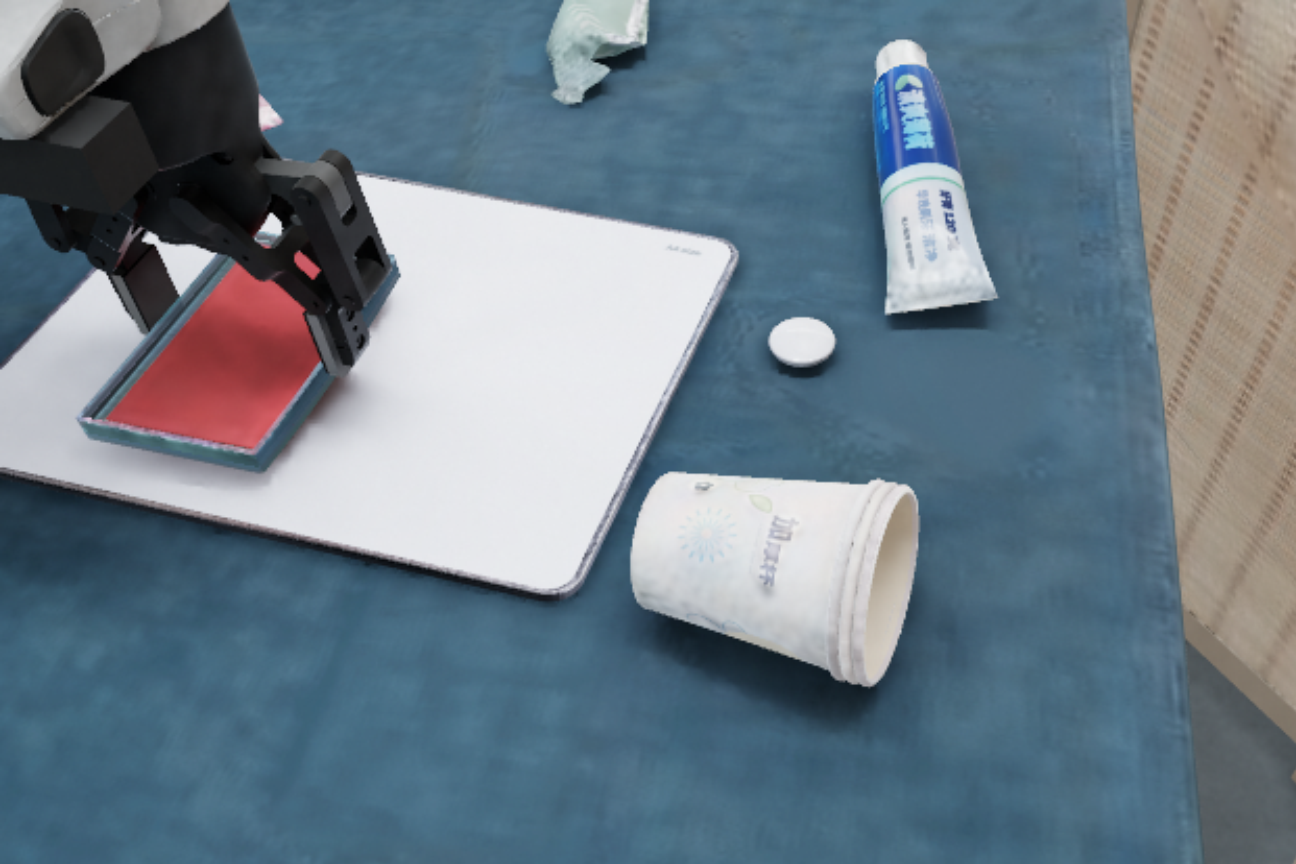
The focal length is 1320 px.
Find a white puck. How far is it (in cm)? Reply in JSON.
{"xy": [800, 332], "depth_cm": 58.9}
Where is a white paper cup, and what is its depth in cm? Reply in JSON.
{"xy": [735, 585], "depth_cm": 45.2}
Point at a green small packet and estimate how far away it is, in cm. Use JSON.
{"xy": [585, 38], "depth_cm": 73.3}
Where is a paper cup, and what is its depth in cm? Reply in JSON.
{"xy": [858, 539], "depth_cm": 43.7}
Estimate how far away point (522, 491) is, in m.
0.535
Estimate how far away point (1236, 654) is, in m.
1.267
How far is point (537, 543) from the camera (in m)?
0.517
